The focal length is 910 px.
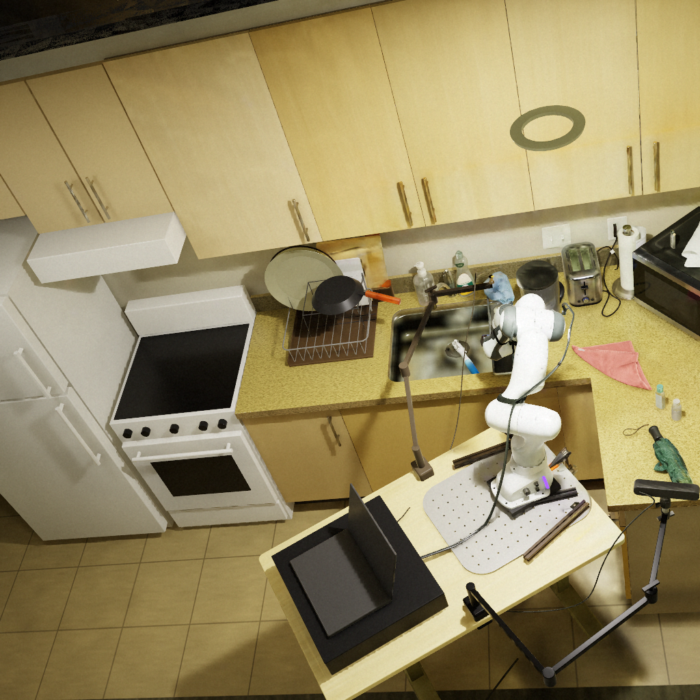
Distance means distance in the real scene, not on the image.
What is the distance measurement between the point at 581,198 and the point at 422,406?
1.079 metres

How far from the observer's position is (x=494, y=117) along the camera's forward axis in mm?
3162

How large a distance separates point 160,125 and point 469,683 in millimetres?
2522

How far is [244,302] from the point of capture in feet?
13.958

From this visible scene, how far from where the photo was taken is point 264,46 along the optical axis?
9.971 feet

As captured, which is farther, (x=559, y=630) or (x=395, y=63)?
(x=559, y=630)

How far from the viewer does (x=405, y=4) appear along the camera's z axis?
113.91 inches

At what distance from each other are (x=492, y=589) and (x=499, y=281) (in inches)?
56.46

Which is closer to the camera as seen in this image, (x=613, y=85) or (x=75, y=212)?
(x=613, y=85)

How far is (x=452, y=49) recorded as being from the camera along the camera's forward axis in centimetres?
299.1

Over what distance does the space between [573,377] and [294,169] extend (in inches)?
53.37

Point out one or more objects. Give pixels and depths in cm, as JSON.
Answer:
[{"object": "pan", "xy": [342, 288], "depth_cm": 381.2}, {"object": "cabinet door", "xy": [318, 116], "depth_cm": 321.8}, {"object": "laptop", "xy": [342, 584], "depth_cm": 310.0}]

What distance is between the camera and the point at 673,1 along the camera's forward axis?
281.2cm

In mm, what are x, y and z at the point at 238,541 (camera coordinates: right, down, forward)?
(-553, 955, 4544)

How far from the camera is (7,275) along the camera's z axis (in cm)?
364.0

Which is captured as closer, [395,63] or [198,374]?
[395,63]

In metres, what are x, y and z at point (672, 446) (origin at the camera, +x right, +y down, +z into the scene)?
(1.136, 0.339, 3.216)

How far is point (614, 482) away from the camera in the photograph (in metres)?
3.231
